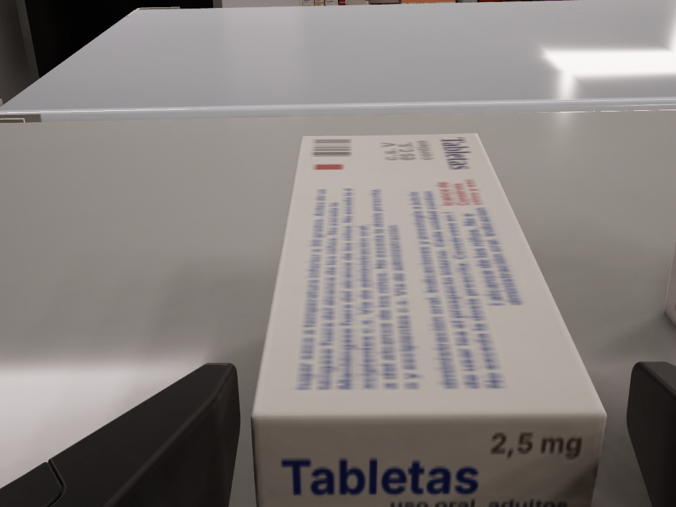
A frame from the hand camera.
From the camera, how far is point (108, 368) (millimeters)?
Approximately 194 mm.
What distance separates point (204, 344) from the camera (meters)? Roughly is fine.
Approximately 0.20 m.
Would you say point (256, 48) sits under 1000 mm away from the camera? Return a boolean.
True
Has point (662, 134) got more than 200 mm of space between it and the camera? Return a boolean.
True
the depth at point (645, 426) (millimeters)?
Approximately 101 mm.
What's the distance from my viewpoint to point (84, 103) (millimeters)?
Approximately 414 mm.
